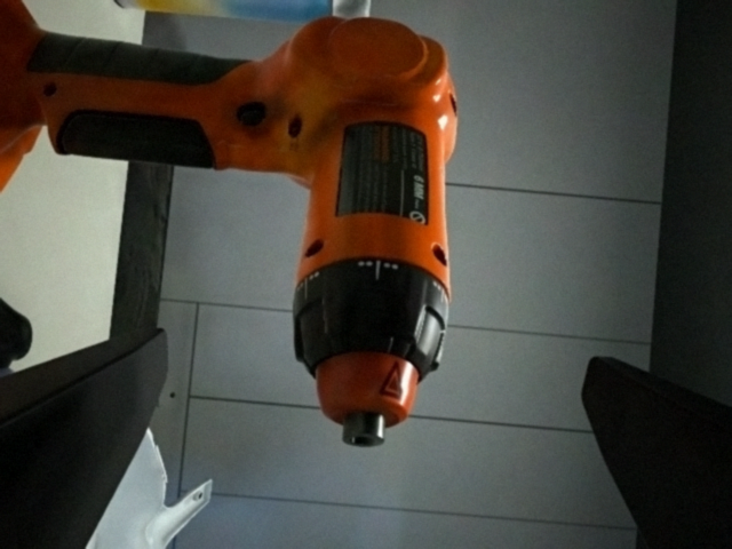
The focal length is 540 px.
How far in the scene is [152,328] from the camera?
10.4 cm

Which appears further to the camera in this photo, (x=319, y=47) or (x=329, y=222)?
(x=319, y=47)

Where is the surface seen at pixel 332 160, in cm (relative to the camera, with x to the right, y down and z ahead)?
(-1.2, -3.9, 18.7)

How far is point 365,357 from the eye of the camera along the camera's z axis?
15.0cm

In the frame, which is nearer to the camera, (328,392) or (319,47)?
(328,392)

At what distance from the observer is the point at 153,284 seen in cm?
160.8

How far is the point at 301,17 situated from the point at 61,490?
0.45 meters

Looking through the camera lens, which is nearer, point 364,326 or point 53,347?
point 364,326

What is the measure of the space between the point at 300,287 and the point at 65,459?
97 millimetres

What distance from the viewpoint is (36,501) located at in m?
0.07

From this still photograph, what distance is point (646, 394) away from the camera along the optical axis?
0.09 m

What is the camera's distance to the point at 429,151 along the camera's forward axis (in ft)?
0.63

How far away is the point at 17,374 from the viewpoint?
7.6cm

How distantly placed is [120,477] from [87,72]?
17.3cm

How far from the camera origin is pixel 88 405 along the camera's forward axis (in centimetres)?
7.9

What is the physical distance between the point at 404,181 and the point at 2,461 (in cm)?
13.7

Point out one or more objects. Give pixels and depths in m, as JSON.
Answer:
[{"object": "orange drill", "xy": [384, 241], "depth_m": 0.160}]

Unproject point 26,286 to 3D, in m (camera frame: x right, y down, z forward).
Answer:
(-0.229, 0.008, 0.366)
